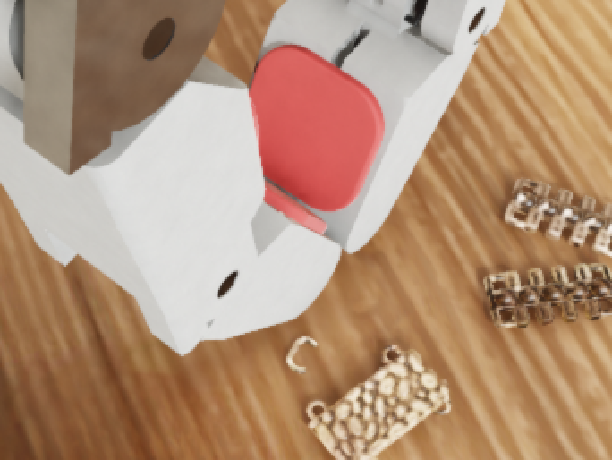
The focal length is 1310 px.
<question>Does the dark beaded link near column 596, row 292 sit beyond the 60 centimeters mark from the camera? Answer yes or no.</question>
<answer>No.</answer>
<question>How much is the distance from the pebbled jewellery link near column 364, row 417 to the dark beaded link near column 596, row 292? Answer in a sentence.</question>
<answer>The real-world distance between the pebbled jewellery link near column 364, row 417 and the dark beaded link near column 596, row 292 is approximately 5.9 centimeters.</answer>
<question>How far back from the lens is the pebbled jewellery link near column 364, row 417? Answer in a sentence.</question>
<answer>The scene depth at the pebbled jewellery link near column 364, row 417 is 27.0 centimeters.</answer>
